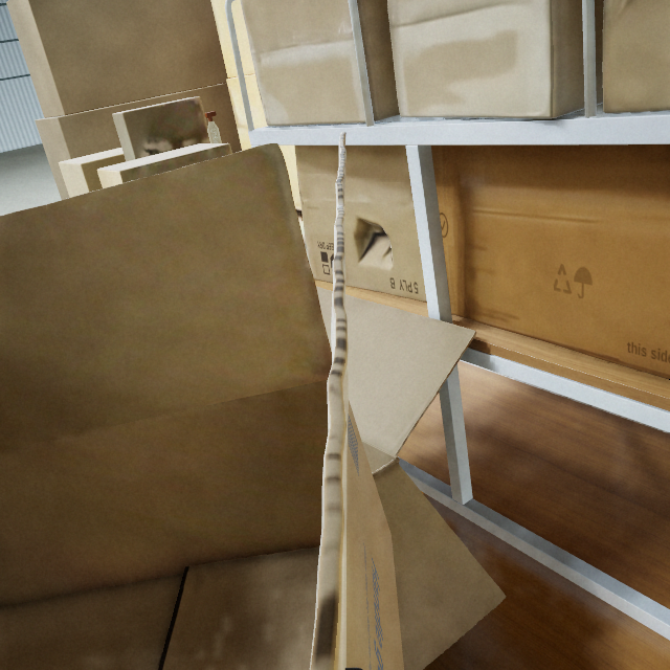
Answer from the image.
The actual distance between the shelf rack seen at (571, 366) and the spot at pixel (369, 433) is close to 27.9 cm.
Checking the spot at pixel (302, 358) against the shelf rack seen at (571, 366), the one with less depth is the spot at pixel (302, 358).
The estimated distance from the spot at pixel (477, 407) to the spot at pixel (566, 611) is 56.8 cm.
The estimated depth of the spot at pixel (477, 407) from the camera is 143.6 cm.
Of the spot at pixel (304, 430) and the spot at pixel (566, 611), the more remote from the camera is the spot at pixel (566, 611).
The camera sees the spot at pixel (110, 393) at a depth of 53.6 cm.
